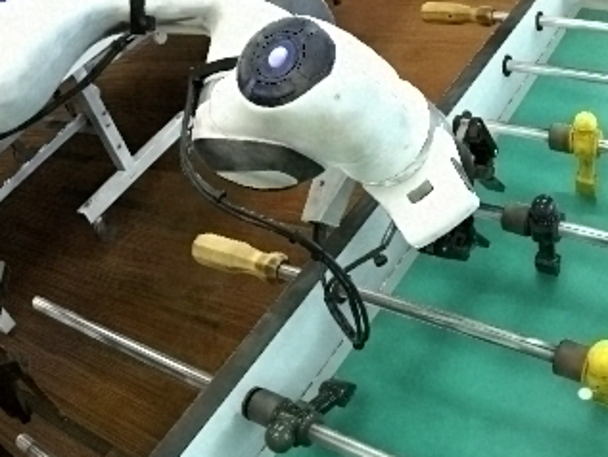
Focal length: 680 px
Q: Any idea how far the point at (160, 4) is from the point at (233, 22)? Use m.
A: 0.062 m
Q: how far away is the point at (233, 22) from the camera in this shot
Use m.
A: 0.531 m
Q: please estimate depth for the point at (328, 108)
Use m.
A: 0.440 m
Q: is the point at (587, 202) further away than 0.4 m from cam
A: yes
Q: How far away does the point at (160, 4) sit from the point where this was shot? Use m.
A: 0.533 m
